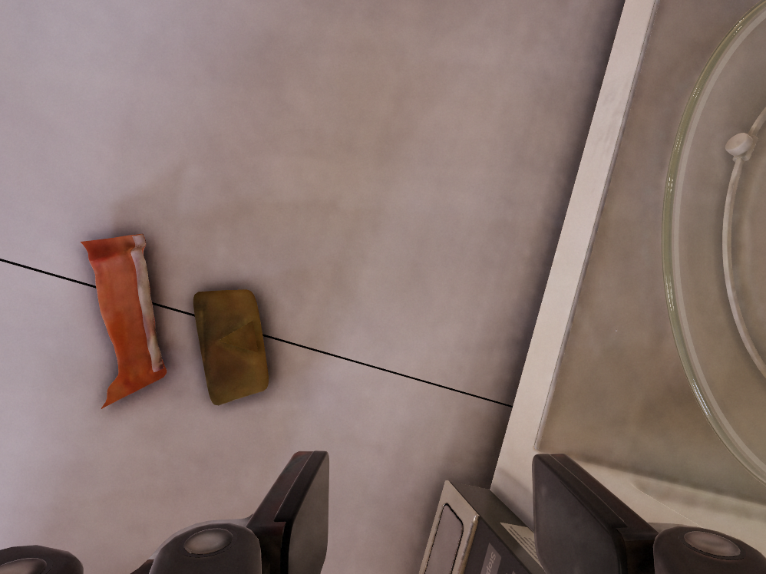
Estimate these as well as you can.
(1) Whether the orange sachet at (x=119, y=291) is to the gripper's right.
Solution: Nope.
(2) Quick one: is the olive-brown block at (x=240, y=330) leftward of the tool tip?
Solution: Yep.
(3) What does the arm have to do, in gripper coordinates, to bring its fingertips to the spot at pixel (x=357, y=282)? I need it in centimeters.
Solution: It's 3.2 cm left, 5.9 cm up and 18.6 cm forward.
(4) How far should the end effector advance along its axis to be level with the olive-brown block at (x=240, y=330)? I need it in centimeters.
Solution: Close to 15.7 cm.
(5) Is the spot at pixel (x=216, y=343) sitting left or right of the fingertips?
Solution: Left.
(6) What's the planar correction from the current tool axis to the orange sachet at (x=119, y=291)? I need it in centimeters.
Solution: Move 15.6 cm left and 5.1 cm up.
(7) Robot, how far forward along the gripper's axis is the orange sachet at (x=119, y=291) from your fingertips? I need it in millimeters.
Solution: Around 138 mm forward.
